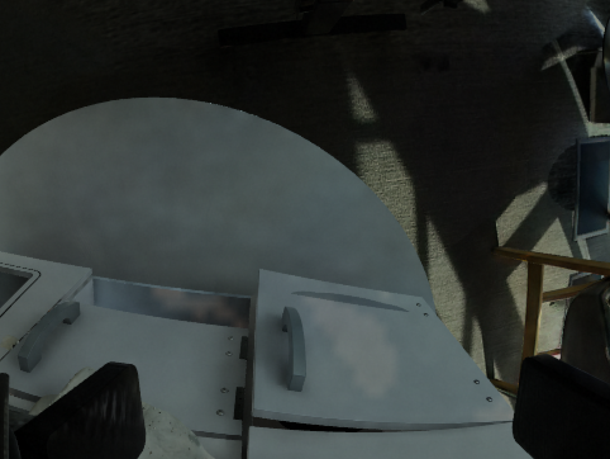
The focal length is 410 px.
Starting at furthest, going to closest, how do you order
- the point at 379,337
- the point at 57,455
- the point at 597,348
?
the point at 597,348, the point at 379,337, the point at 57,455

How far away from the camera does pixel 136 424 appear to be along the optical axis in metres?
0.077

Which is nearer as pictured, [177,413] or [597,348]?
[177,413]

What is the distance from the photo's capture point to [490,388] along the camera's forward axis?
0.379 metres

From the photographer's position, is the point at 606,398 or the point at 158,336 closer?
the point at 606,398

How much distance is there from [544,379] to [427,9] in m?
0.653

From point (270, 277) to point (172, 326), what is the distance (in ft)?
0.513

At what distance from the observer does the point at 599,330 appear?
0.924m

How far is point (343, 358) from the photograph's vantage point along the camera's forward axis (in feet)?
1.293

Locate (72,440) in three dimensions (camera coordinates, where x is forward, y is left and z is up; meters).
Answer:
(0.052, 0.036, -0.034)

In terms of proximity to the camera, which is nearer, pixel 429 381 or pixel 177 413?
pixel 177 413

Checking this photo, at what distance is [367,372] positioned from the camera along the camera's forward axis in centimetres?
37.8

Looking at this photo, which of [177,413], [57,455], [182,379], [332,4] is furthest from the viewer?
[332,4]

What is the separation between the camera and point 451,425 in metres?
0.317

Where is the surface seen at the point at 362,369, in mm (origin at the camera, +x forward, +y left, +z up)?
(380, -56, -137)

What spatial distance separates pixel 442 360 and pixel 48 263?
556 mm

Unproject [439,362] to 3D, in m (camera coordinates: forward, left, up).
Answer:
(0.421, -0.148, -0.149)

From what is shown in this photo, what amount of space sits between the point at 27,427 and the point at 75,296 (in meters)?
0.517

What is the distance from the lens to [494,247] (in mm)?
1483

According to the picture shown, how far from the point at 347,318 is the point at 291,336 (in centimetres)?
13.9

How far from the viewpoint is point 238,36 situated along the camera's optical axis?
43.42 inches

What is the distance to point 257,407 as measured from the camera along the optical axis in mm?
293

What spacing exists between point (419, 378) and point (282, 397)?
0.149 meters
